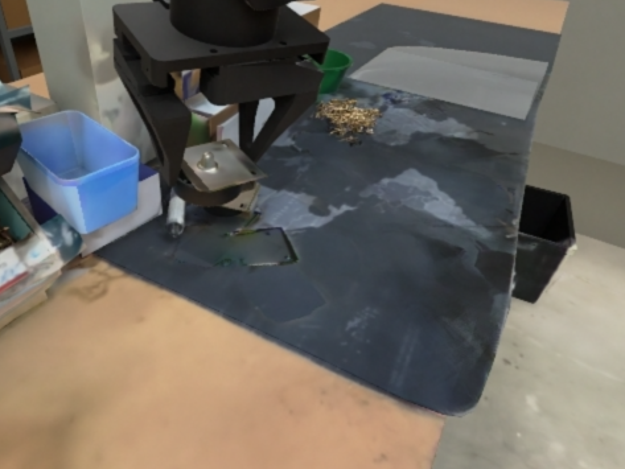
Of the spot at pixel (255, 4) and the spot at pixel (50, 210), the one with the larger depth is the spot at pixel (50, 210).
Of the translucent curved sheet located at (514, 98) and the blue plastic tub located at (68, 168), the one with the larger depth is the translucent curved sheet.
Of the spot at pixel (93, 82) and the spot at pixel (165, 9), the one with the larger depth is the spot at pixel (93, 82).
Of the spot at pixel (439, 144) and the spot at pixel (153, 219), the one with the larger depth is the spot at pixel (439, 144).
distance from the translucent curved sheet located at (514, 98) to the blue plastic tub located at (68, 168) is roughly 660 millimeters
